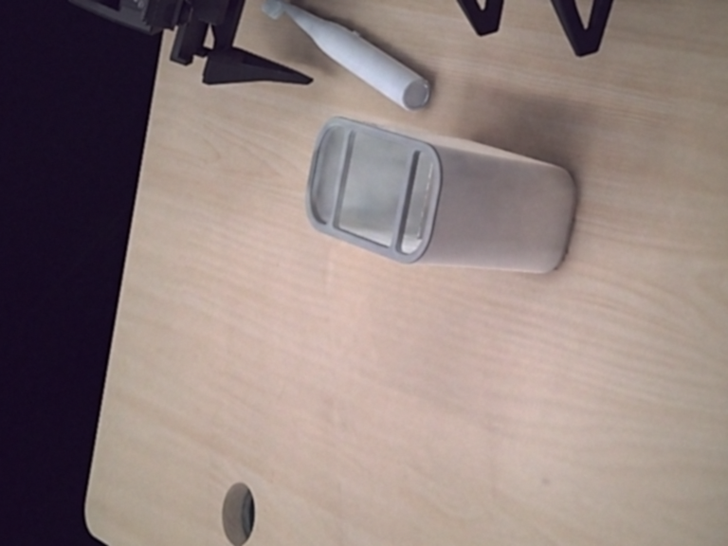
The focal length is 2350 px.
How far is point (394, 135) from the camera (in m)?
1.495
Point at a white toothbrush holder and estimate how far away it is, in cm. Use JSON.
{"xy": [428, 185], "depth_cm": 158.1}
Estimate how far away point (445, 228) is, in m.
1.461
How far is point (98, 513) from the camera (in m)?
2.023
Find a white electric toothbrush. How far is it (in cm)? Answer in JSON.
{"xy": [376, 61], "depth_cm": 168.4}
